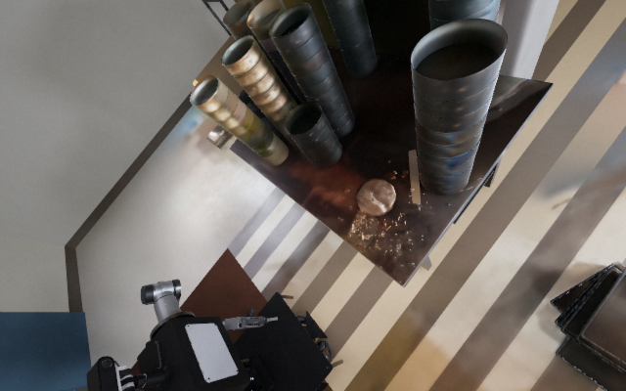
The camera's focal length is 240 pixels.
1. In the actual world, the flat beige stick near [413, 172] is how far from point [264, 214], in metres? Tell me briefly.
Roughly 1.52 m.
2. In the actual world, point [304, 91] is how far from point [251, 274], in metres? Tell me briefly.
Roughly 1.55 m.
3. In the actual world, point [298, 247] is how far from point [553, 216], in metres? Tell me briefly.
Roughly 1.52 m.
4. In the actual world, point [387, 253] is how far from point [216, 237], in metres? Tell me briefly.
Roughly 1.92 m.
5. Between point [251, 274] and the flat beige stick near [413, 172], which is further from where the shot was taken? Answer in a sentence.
The farther one is point [251, 274].
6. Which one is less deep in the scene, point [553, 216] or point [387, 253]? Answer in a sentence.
Point [387, 253] is closer to the camera.
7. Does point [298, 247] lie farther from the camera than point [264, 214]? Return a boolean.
false
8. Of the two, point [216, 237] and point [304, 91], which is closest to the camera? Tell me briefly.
Looks like point [304, 91].
